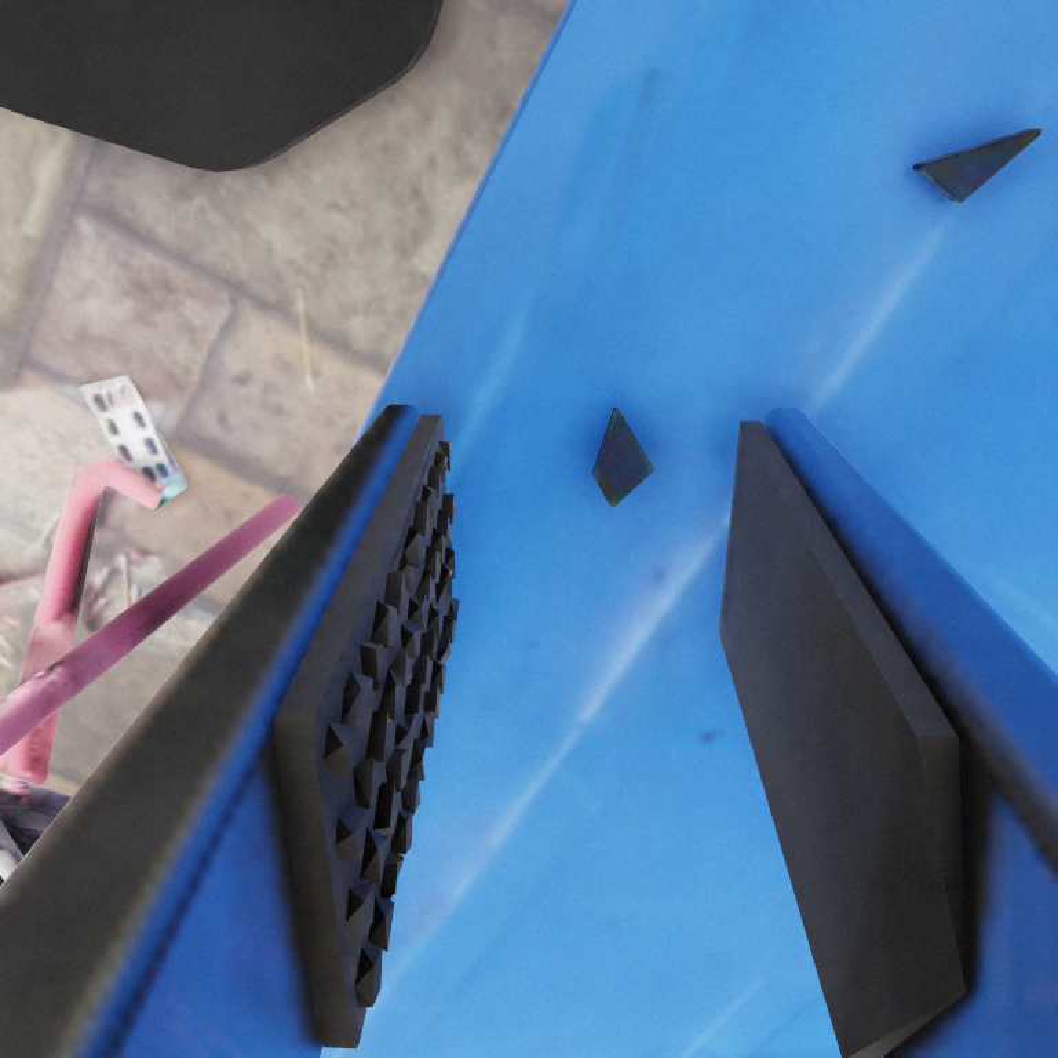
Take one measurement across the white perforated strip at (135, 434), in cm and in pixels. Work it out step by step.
Real span ≈ 9.8 cm
Opposite edges: (102, 380), (173, 497)
Apparent span = √((173 − 102)² + (497 − 380)²) = 137 px
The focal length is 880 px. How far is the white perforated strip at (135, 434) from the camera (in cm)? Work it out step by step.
Distance from the camera = focal length × real span ÷ apparent span = 880 × 9.8 ÷ 137 = 62.9 cm
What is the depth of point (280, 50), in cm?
52.2
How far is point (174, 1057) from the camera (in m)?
0.032
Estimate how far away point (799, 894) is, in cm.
6.2
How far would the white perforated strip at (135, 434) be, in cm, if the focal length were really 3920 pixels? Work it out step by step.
Distance from the camera = focal length × real span ÷ apparent span = 3920 × 9.8 ÷ 137 = 280.4 cm
